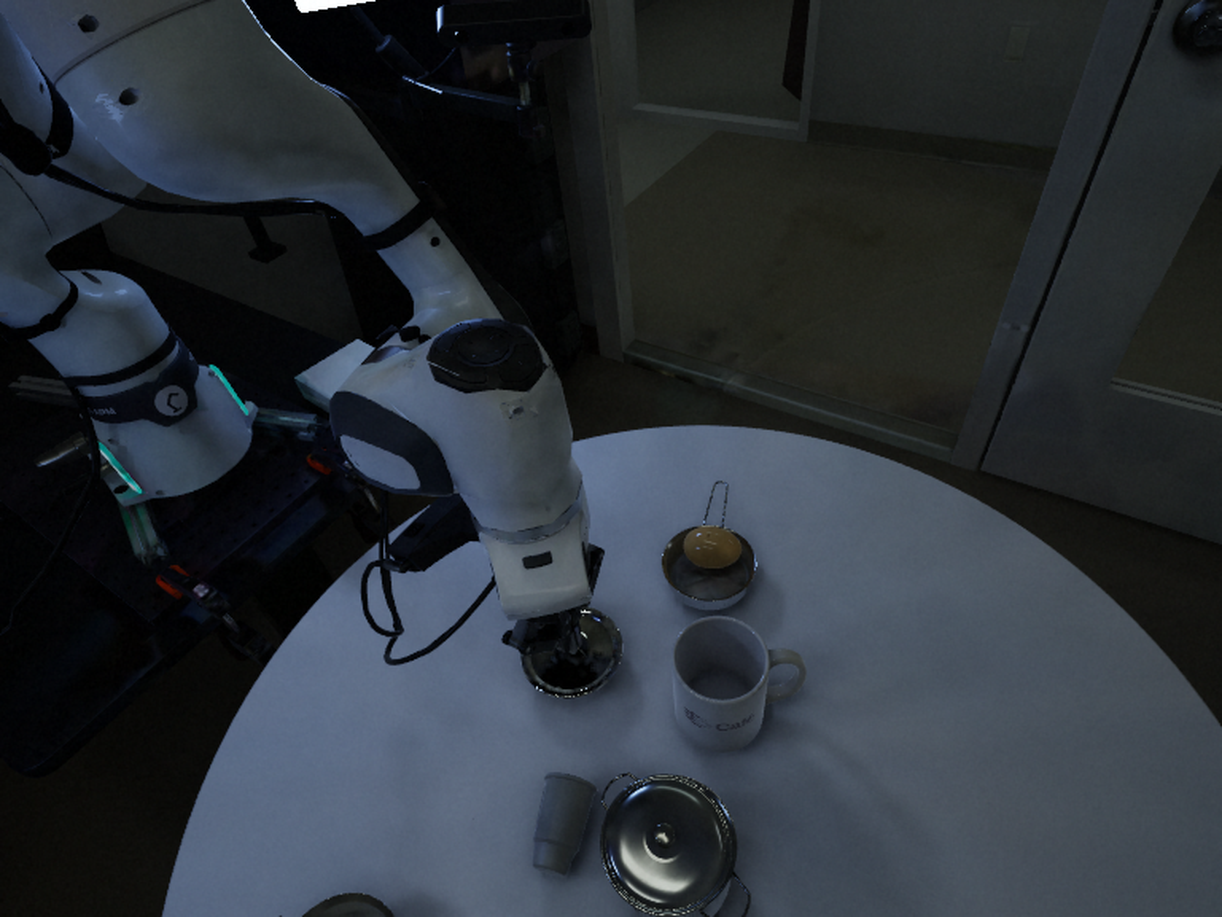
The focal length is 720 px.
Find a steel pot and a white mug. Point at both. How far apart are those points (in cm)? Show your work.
Steel pot: at (719, 900), depth ≈ 53.3 cm
White mug: at (724, 682), depth ≈ 68.1 cm
Offset across the image ≈ 12.0 cm
Depth offset = 68.1 − 53.3 = 14.8 cm
Distance = √(offset across the image² + depth offset²) = √(12.0² + 14.8²) = 19.1 cm
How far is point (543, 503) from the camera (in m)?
0.498
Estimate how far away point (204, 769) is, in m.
1.442
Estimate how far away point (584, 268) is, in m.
2.104
